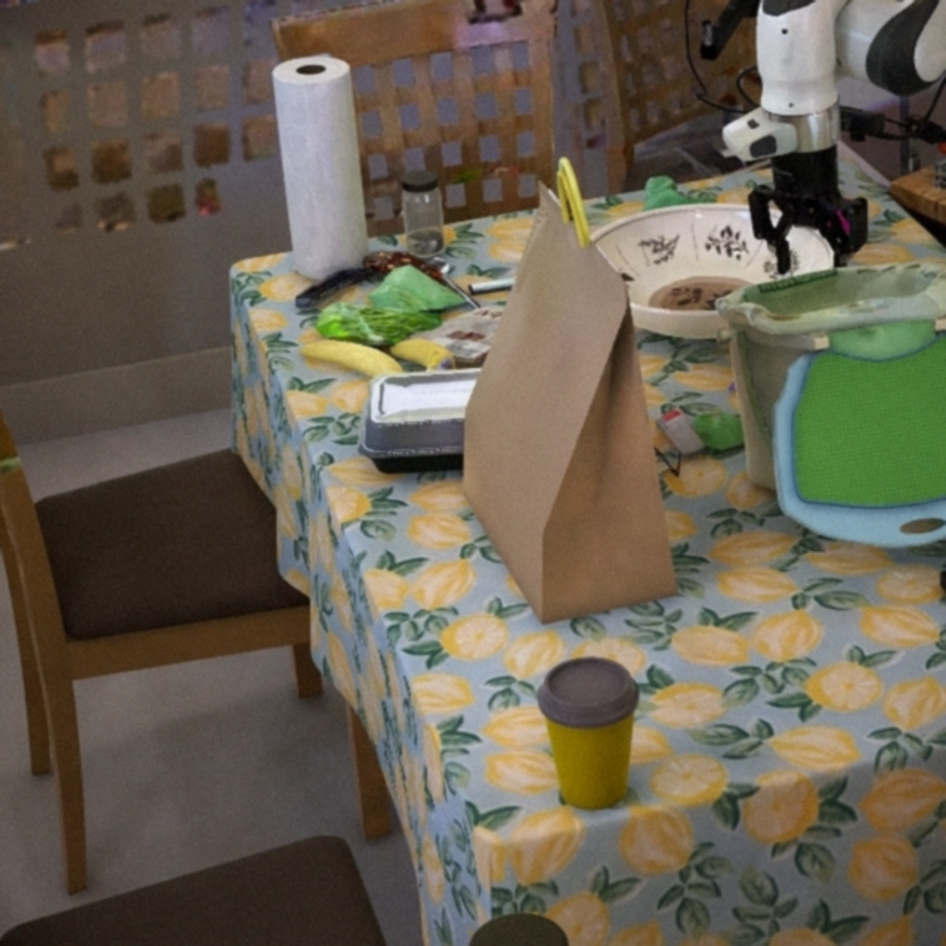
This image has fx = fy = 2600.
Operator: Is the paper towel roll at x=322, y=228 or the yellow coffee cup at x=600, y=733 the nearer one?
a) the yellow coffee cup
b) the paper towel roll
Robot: a)
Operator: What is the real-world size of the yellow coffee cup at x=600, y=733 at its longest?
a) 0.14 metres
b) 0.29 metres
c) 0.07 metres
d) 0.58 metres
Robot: a)
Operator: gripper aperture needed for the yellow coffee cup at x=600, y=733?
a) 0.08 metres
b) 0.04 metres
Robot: a)
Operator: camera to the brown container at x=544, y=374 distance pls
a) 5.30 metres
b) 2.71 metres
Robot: b)
